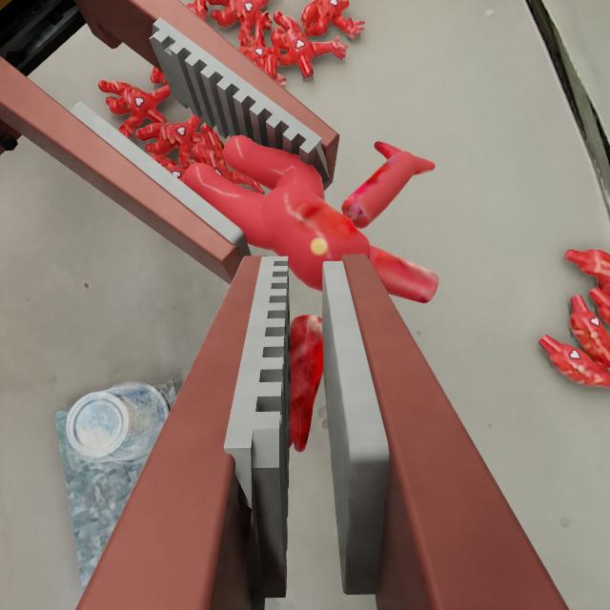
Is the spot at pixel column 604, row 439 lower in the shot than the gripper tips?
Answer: Yes
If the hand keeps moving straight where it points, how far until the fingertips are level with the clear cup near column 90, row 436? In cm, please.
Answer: 7.8 centimeters
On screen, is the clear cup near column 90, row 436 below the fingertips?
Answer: Yes
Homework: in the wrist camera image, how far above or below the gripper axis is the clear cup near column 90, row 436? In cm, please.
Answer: Down by 9.7 centimeters
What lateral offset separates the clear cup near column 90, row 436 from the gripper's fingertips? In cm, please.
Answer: Left by 8.7 centimeters
